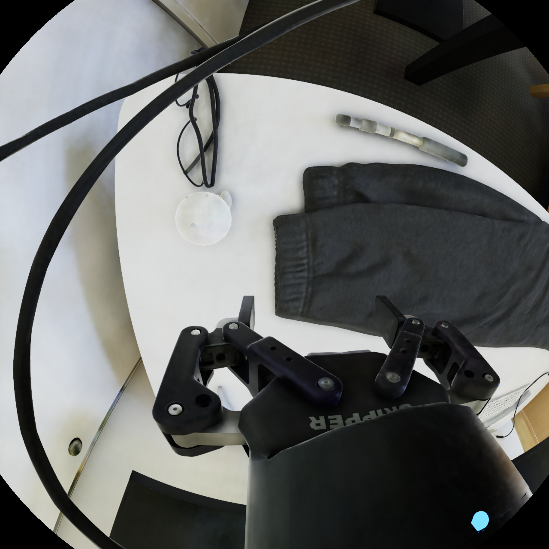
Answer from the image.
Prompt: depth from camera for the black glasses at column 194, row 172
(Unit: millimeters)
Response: 198

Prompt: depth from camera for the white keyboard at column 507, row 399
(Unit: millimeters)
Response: 378

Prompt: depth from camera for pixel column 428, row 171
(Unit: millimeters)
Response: 179

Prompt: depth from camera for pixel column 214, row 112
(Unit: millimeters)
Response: 174

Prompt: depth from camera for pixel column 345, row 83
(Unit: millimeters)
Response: 684

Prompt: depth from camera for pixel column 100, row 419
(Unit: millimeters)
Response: 444

